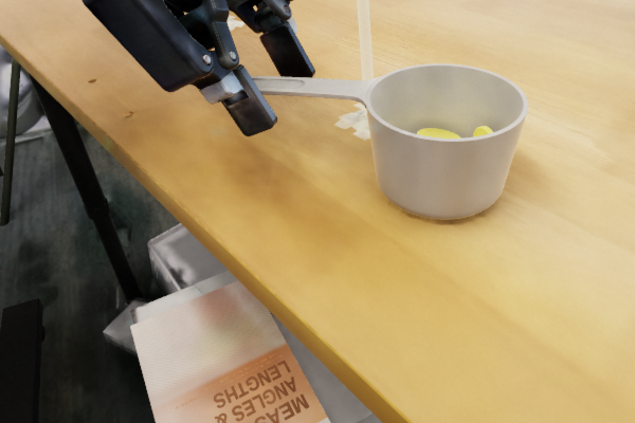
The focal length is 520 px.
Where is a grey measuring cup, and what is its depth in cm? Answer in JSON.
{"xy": [475, 175], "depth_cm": 26.0}
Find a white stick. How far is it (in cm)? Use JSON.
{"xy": [365, 68], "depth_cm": 35.4}
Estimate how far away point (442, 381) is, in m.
0.208
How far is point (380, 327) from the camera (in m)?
0.230
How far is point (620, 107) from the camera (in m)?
0.377
